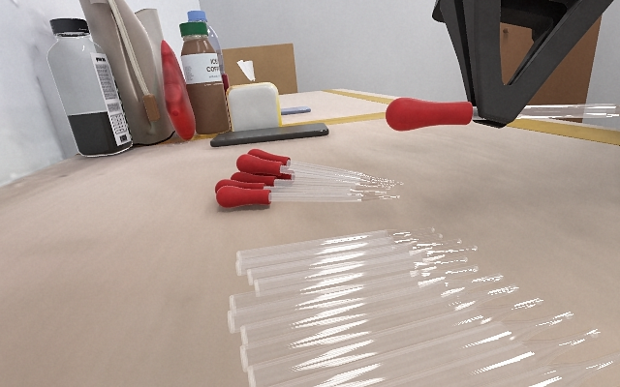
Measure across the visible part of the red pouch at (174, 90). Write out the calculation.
Actual size: about 16.3 cm
Edge pixels: (162, 40), (187, 140)
Size in the image = sqrt((187 - 162)^2 + (140 - 40)^2) = 103 px
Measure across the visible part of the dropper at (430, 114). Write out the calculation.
Actual size: about 4.1 cm
Edge pixels: (385, 114), (478, 114)
Size in the image = 478 - 385 = 93 px
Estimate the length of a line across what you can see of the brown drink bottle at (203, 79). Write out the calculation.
Actual size: about 15.4 cm
Edge pixels: (195, 35), (213, 134)
Size in the image = sqrt((213 - 195)^2 + (134 - 35)^2) = 101 px
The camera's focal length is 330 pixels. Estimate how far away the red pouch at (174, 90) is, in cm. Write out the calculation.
Depth = focal length * actual size / size in the image = 330 * 16.3 / 103 = 52.2 cm
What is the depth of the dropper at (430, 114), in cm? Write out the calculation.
Depth = focal length * actual size / size in the image = 330 * 4.1 / 93 = 14.5 cm
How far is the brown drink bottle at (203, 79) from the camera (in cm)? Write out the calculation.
Depth = focal length * actual size / size in the image = 330 * 15.4 / 101 = 50.3 cm
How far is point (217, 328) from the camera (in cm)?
11.7
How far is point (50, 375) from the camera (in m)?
0.104
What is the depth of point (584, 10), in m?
0.134
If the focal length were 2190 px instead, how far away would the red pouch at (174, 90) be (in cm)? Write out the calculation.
Depth = focal length * actual size / size in the image = 2190 * 16.3 / 103 = 346.6 cm
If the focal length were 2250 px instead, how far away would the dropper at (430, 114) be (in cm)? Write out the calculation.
Depth = focal length * actual size / size in the image = 2250 * 4.1 / 93 = 99.2 cm
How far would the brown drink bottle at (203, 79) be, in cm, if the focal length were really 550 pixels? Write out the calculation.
Depth = focal length * actual size / size in the image = 550 * 15.4 / 101 = 83.9 cm
